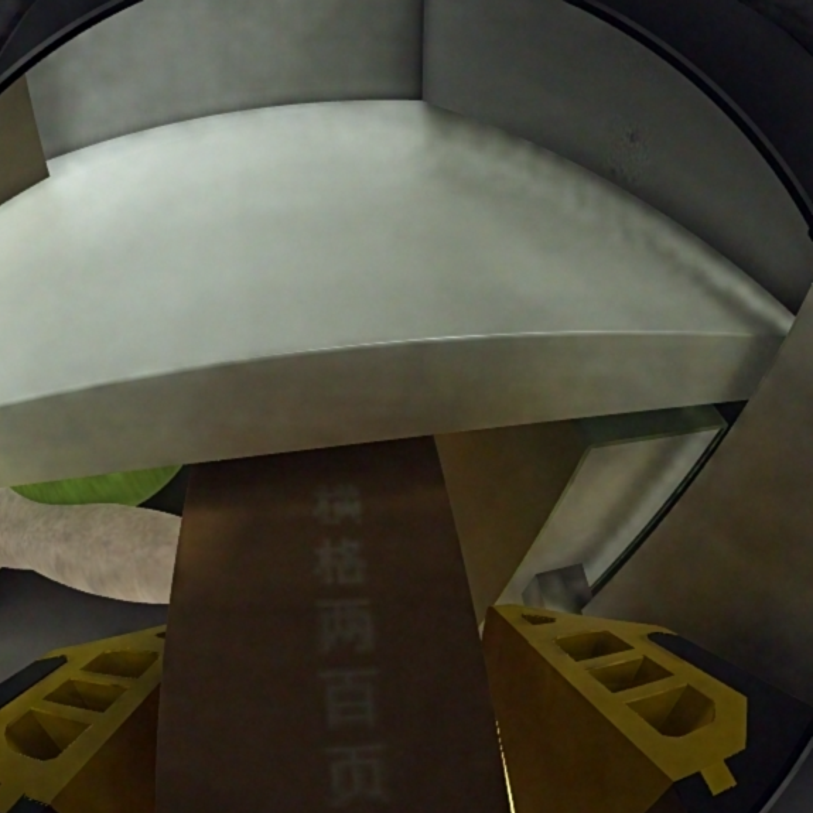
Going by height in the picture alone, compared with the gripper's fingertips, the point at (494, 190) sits higher.
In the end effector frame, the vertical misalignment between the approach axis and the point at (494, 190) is 0.091 m up.
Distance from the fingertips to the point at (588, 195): 0.112 m.
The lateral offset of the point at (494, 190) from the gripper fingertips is 0.029 m right.
